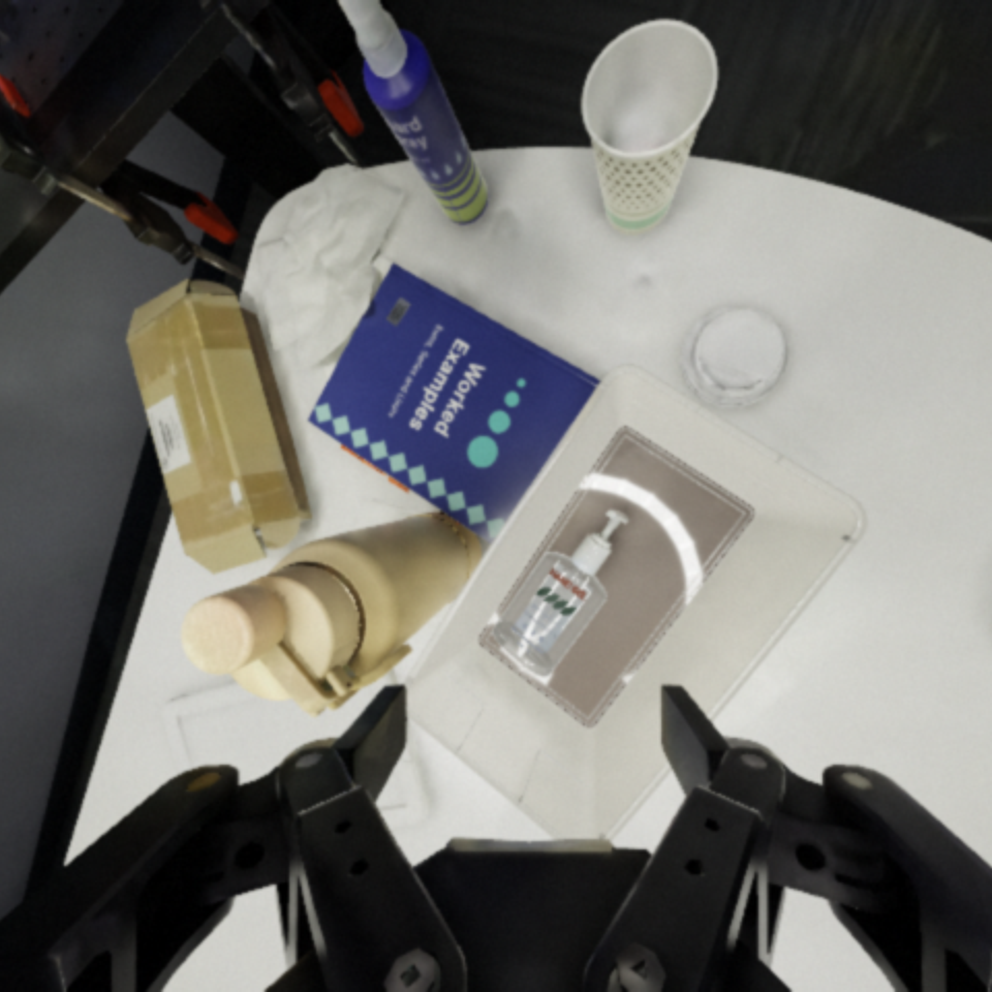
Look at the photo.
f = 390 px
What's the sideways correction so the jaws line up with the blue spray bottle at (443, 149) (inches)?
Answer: Left: 3.0 inches.
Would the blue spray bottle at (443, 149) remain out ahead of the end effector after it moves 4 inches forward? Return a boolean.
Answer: True
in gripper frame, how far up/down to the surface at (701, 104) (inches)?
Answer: Up: 14.1 inches.
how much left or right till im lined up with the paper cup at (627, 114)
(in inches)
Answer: Right: 2.9 inches.
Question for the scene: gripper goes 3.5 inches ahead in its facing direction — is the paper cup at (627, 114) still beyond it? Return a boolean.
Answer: True
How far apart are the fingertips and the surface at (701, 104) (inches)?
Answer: 15.7 inches.
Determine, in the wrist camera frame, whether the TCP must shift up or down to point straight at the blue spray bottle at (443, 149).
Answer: Up.
